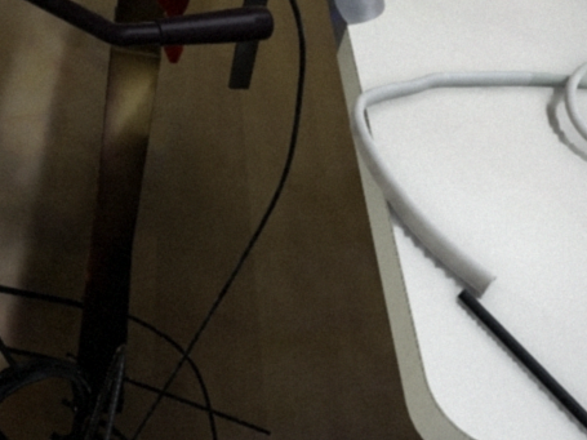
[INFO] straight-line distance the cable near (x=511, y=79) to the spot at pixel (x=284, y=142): 1.055m
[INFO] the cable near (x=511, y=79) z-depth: 0.512m
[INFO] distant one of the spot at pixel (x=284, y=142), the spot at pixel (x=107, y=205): the spot at pixel (x=284, y=142)
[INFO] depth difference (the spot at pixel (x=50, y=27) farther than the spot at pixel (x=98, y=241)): 0.494m
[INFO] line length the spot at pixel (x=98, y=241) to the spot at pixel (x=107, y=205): 0.080m
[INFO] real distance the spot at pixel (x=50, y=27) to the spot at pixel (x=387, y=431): 1.094m
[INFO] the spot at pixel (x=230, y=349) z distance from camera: 1.171m
